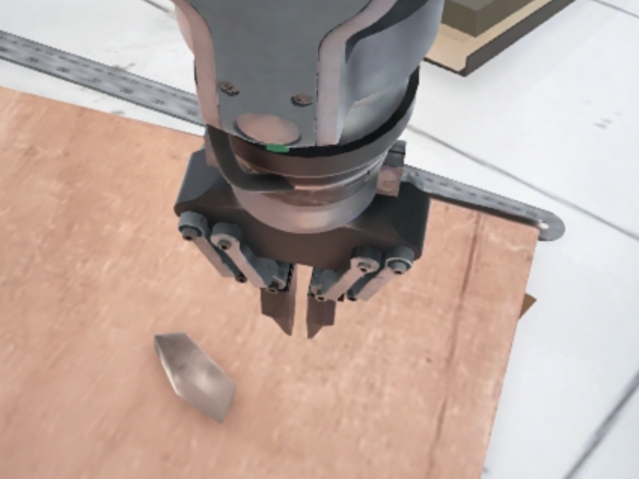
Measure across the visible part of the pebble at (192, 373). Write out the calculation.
Actual size ≈ 2.3 cm
Edges: (175, 391), (209, 358)
Apparent size = √((209 - 175)² + (391 - 358)²) = 47 px
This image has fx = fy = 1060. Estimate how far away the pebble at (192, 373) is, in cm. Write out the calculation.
Depth = focal length × actual size / apparent size = 1060 × 2.3 / 47 = 51.9 cm
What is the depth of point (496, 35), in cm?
83.6
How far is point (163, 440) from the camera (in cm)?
50.5
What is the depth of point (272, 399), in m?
0.53
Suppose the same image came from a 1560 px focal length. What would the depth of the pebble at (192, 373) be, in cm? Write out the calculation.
Depth = focal length × actual size / apparent size = 1560 × 2.3 / 47 = 76.3 cm
